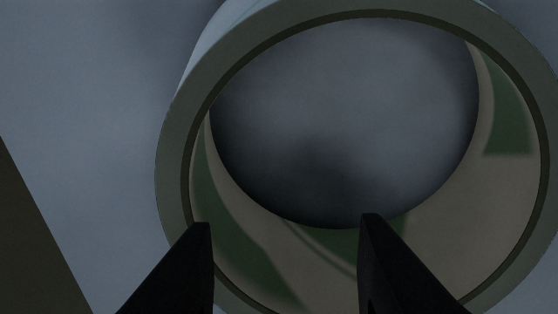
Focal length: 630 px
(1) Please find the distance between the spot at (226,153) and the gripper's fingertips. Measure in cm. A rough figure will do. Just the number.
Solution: 7
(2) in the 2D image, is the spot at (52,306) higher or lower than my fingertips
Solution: Lower.
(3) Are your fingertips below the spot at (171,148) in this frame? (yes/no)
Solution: Yes.
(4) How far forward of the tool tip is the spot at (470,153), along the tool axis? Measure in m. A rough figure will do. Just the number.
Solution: 0.06
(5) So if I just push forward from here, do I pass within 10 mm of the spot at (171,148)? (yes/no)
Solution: No.
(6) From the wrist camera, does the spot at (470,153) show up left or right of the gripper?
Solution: right
